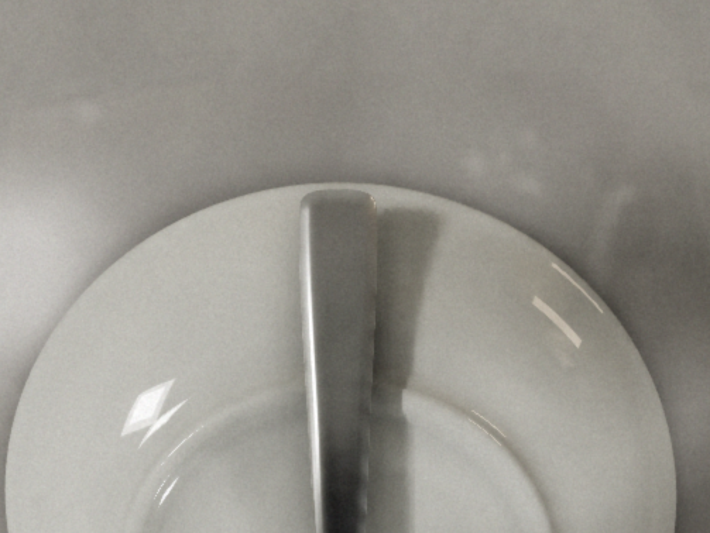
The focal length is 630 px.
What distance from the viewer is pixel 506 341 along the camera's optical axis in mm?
139

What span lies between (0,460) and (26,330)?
0.040 metres

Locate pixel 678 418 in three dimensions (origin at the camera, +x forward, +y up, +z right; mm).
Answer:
(158, -40, 92)

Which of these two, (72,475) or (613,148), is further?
(613,148)

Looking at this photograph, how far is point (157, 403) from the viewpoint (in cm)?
13.5

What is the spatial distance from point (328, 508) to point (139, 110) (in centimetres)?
11.2

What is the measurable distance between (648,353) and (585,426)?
35 mm

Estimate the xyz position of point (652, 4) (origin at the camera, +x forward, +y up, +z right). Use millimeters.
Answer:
(160, 79, 86)

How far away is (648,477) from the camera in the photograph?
146 millimetres

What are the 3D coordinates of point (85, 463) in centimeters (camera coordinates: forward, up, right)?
(13.6, -4.6, -6.5)

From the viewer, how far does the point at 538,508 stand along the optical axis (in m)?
0.131

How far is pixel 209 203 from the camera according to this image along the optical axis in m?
0.158

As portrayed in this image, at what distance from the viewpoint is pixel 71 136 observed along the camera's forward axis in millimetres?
158

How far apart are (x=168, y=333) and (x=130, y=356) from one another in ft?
0.037

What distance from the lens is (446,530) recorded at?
13.3 cm

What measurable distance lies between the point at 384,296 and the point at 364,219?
0.022 m

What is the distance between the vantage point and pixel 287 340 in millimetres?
136

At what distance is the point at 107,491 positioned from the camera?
134mm

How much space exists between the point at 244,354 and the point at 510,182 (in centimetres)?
8.0
